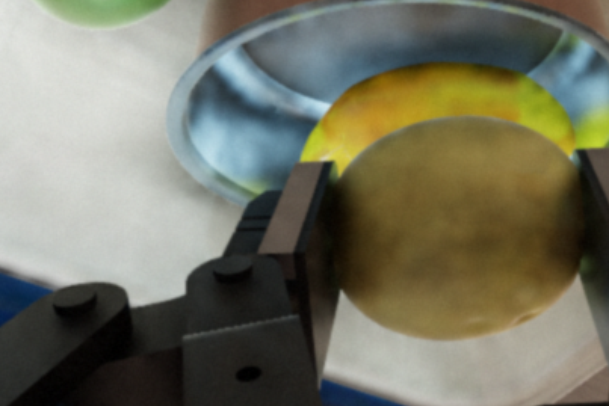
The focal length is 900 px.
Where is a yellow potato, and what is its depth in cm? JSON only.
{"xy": [470, 248], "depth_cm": 13.9}
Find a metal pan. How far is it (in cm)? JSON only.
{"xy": [266, 26], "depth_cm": 15.4}
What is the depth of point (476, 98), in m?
0.202
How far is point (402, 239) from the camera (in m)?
0.140
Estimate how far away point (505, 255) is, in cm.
14.0
